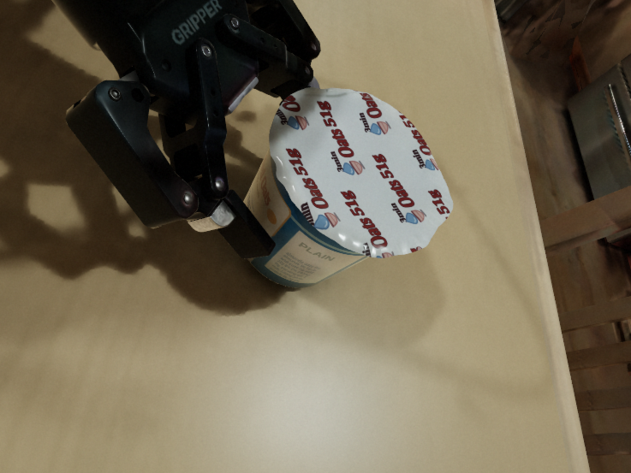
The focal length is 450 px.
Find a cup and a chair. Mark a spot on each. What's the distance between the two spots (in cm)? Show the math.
Cup: pixel (321, 161), depth ≈ 21.4 cm
Chair: pixel (626, 203), depth ≈ 49.4 cm
Difference in the image plane ≈ 36.8 cm
Depth difference = 49.4 − 21.4 = 28.0 cm
Distance = √(difference in the image plane² + depth difference²) = √(36.8² + 28.0²) = 46.2 cm
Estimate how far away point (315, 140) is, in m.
0.217
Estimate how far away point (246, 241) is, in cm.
22.2
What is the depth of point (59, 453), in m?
0.199
